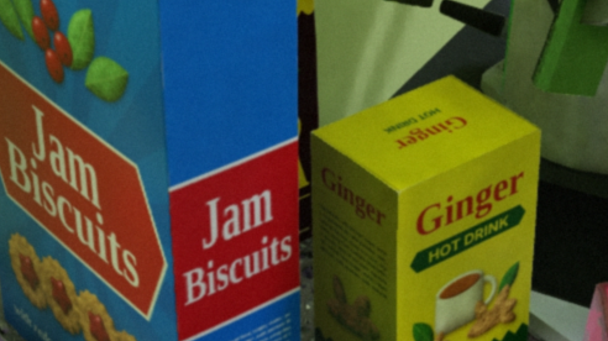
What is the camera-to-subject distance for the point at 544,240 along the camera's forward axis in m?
1.110

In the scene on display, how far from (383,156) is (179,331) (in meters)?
0.090

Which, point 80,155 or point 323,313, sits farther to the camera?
point 323,313

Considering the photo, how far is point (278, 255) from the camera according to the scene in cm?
54.4

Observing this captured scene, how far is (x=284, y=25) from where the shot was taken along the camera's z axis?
500 mm

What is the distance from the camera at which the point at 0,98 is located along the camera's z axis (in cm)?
58.5

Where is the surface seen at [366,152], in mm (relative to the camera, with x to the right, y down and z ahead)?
(21, -6, 547)

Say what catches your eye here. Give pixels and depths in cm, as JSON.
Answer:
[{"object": "small yellow box", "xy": [450, 262], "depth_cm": 56.0}]

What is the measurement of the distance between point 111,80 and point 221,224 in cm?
5.8

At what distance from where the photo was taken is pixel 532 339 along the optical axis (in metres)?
0.625

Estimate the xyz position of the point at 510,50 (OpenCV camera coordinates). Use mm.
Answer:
(135, -79, 1050)

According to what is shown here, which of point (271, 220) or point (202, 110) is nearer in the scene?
point (202, 110)

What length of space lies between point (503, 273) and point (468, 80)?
0.536 m

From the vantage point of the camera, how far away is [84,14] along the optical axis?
1.659ft

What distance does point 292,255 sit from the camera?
54.9 cm

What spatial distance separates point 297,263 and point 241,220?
0.036 metres

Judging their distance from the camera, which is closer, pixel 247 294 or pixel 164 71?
pixel 164 71

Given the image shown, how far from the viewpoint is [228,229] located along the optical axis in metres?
0.524
